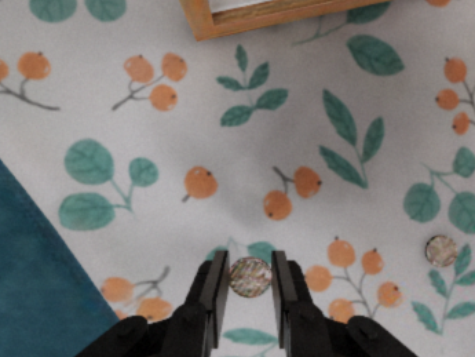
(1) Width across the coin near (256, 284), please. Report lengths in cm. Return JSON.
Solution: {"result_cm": 2.3}
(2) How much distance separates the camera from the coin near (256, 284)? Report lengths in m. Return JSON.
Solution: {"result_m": 0.118}
